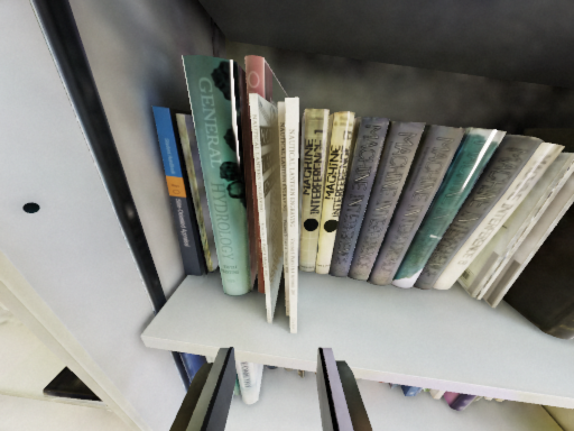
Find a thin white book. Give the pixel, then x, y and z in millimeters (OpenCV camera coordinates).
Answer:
[293, 136], at (4, -52, 110)

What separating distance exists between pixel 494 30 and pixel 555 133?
0.714 feet

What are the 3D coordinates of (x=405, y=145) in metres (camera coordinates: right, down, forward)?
(0.146, -0.087, 0.206)

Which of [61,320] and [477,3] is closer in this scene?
[61,320]

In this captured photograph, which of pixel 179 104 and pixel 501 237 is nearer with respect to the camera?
pixel 179 104

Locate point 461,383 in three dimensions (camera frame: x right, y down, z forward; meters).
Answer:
(0.198, 0.190, 0.189)

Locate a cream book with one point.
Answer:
[316,159]

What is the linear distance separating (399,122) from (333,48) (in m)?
0.191

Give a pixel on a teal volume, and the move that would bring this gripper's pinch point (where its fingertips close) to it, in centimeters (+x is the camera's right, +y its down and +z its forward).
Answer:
[483, 145], offset (23.6, -15.5, 10.8)

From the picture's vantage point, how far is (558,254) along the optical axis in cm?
24.8

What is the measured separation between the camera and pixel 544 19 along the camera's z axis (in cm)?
16.6

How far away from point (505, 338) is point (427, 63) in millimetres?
441

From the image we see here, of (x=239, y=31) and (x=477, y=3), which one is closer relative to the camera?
(x=477, y=3)

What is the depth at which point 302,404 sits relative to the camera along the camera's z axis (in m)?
0.430

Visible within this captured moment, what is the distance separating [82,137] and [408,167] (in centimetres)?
32.1

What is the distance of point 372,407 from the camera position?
44.0 centimetres

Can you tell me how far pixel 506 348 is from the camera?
0.229 meters

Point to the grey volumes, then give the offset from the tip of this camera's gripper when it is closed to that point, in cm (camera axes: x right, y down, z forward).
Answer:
(415, 188), offset (17.7, -11.0, 13.6)

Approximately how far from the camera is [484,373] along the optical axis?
200 millimetres

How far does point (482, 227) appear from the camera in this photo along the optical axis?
25.0cm

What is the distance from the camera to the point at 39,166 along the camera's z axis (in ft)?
0.336
